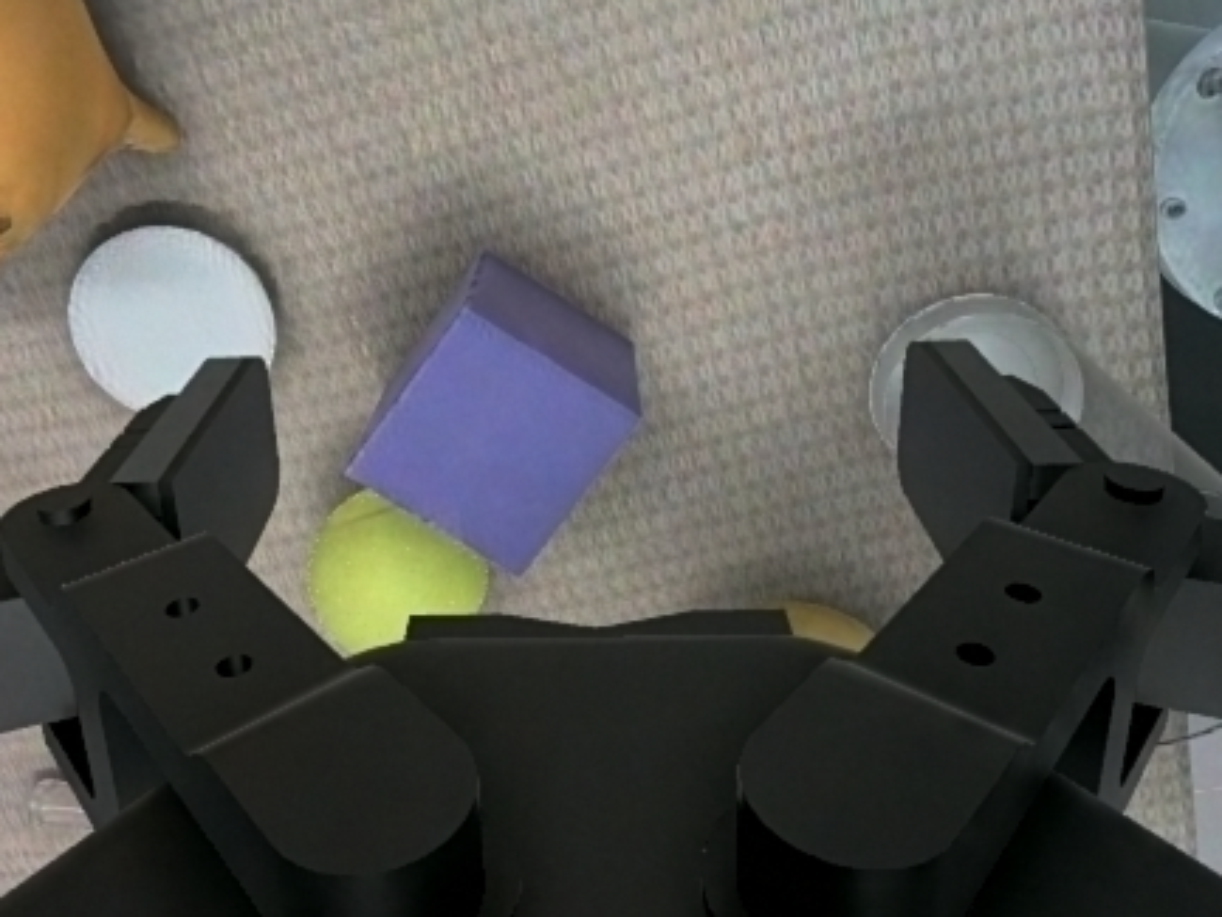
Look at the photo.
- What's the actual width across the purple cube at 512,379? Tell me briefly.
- Around 8.0 cm across.
